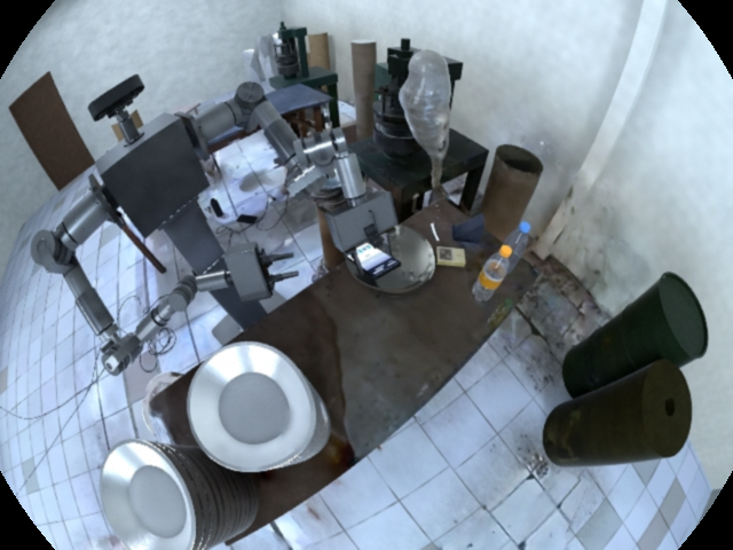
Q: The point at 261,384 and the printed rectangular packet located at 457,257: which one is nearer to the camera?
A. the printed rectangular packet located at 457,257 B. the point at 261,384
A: B. the point at 261,384
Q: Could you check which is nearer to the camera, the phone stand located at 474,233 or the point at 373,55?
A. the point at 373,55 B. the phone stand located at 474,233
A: B. the phone stand located at 474,233
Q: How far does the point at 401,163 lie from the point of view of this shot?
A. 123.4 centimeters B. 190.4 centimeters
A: A. 123.4 centimeters
